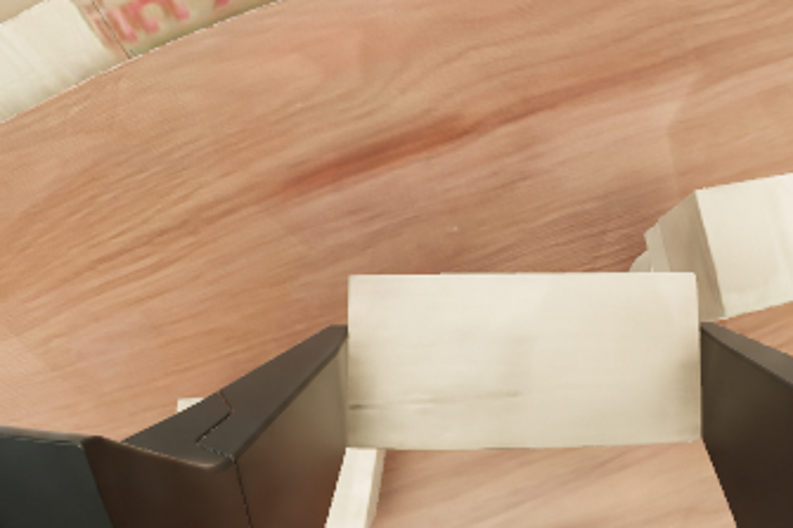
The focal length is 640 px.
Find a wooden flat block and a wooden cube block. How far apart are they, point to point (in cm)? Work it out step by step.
Wooden flat block: at (422, 346), depth ≈ 10.5 cm
Wooden cube block: at (761, 261), depth ≈ 12.9 cm
Gap across the image ≈ 7.8 cm
Depth gap = 12.9 − 10.5 = 2.4 cm
Straight-line distance = √(gap across the image² + depth gap²) = √(7.8² + 2.4²) = 8.2 cm
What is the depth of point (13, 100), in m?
0.244
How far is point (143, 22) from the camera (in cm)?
23.6
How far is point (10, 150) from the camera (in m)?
0.226
